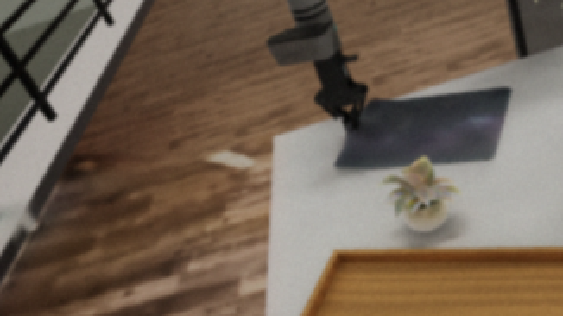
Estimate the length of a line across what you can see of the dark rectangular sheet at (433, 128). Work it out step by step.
Real span ≈ 26.0 cm
Edges: (345, 137), (504, 122)
Apparent span = sqrt((504 - 345)^2 + (137 - 122)^2) = 160 px
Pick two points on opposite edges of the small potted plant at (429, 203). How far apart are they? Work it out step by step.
Real span ≈ 7.9 cm
Edges: (401, 178), (445, 218)
Apparent span = sqrt((445 - 401)^2 + (218 - 178)^2) = 59 px
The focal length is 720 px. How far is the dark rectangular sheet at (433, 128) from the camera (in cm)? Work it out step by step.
Depth = focal length * real span / apparent span = 720 * 26.0 / 160 = 117.0 cm
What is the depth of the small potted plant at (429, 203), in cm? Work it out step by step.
Depth = focal length * real span / apparent span = 720 * 7.9 / 59 = 96.4 cm
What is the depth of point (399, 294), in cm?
87.0
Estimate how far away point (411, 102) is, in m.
1.264
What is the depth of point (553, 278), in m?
0.818
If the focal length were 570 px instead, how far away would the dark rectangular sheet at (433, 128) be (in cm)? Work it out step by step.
Depth = focal length * real span / apparent span = 570 * 26.0 / 160 = 92.6 cm
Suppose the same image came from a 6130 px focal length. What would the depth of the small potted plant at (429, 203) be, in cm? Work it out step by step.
Depth = focal length * real span / apparent span = 6130 * 7.9 / 59 = 820.8 cm
